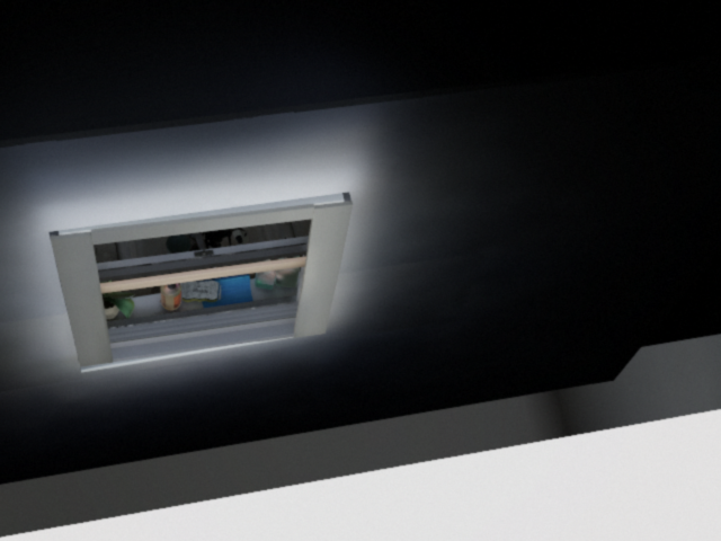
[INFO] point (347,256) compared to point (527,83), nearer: point (527,83)
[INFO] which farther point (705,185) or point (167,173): point (705,185)
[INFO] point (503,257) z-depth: 3.97 m
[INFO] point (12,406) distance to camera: 4.22 m
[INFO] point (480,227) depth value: 3.73 m
